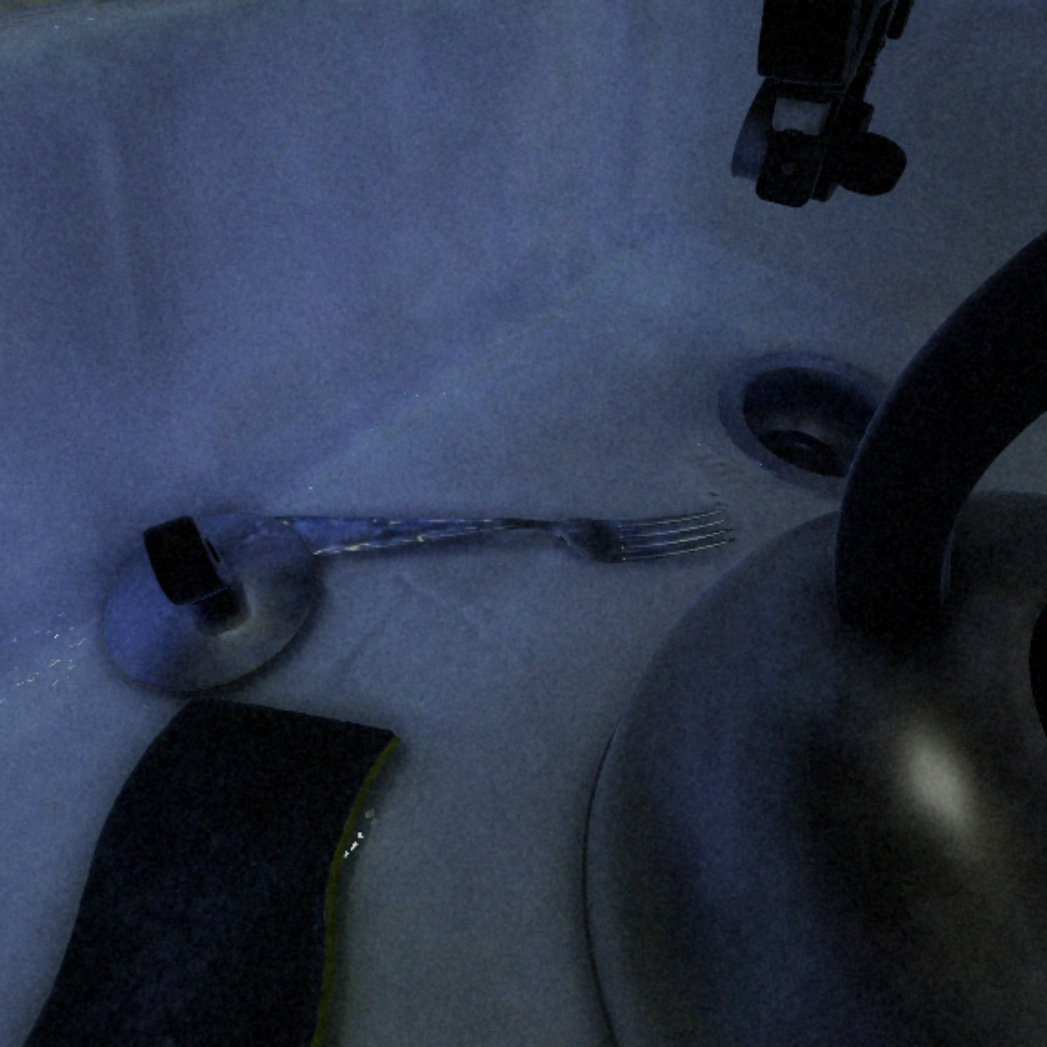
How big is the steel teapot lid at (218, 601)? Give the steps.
True size ≈ 7.5 cm
Opposite edges: (105, 601), (312, 601)
Size in pixels = 312 − 105 = 207 px
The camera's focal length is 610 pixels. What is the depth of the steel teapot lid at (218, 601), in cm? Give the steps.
Distance = focal length × true size / size in pixels = 610 × 7.5 / 207 = 22.1 cm
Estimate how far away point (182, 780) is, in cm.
18.2
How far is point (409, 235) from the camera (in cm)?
29.9
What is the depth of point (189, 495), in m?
0.256
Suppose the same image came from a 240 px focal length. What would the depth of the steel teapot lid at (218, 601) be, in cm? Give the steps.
Distance = focal length × true size / size in pixels = 240 × 7.5 / 207 = 8.7 cm
